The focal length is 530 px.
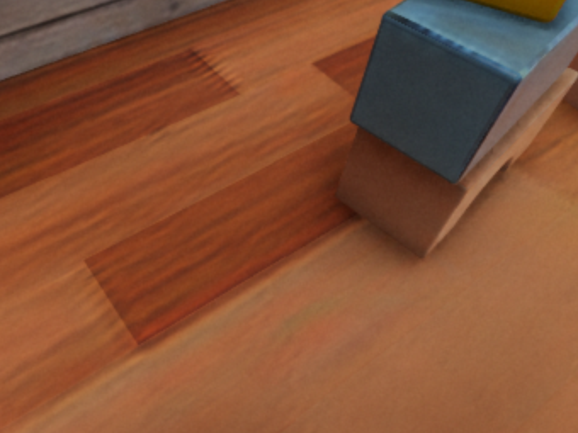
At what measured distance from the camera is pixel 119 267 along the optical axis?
0.13m

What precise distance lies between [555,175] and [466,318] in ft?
0.21

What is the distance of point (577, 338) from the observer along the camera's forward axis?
14.0 centimetres

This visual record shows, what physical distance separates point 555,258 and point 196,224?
0.10m

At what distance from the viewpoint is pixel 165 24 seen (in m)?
0.20

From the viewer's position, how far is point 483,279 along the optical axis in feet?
0.48

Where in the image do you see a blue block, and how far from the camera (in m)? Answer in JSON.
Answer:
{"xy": [449, 58], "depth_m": 0.105}

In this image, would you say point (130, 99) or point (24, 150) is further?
point (130, 99)

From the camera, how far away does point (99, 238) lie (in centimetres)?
13.3

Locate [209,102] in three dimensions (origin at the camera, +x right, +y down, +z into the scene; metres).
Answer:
(-0.029, -0.038, 0.172)

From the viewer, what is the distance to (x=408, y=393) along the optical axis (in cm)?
12.4

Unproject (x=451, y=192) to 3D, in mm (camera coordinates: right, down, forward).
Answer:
(34, -6, 127)

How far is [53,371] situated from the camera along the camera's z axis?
11.0 cm

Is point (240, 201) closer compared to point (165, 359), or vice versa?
point (165, 359)

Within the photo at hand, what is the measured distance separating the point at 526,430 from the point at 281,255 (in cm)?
6.5

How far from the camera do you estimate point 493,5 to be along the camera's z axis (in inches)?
4.40

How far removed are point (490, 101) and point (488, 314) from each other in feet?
0.19

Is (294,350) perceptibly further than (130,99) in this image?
No
